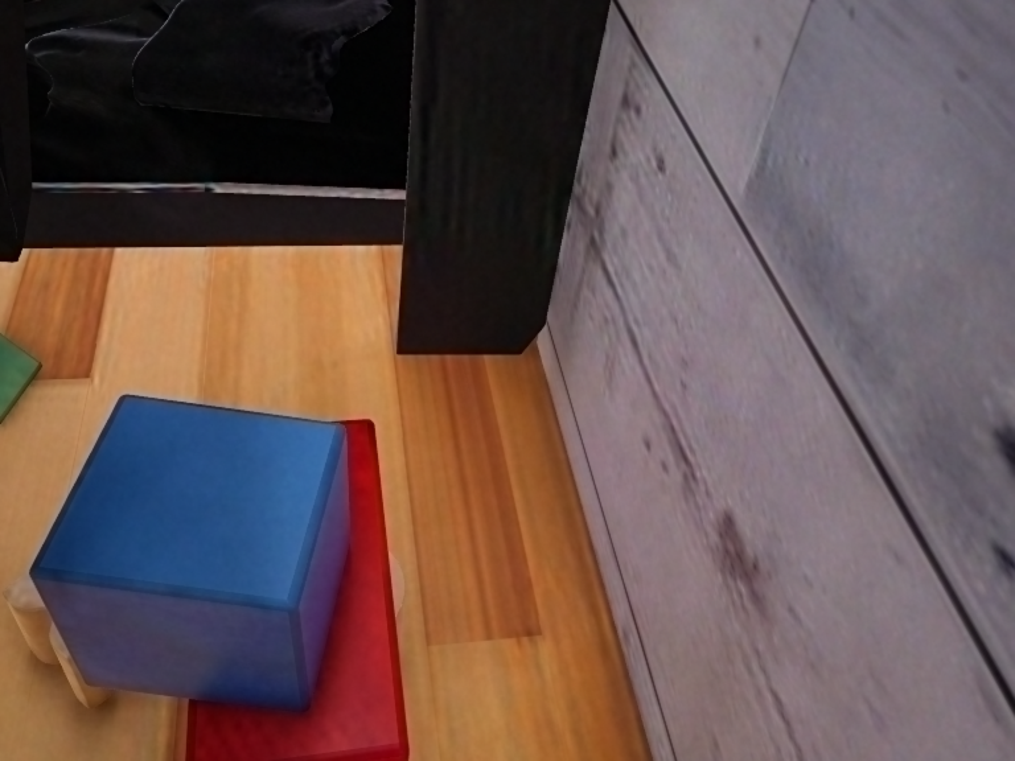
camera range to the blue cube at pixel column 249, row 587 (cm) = 10.5
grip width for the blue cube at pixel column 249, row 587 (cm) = 3.9
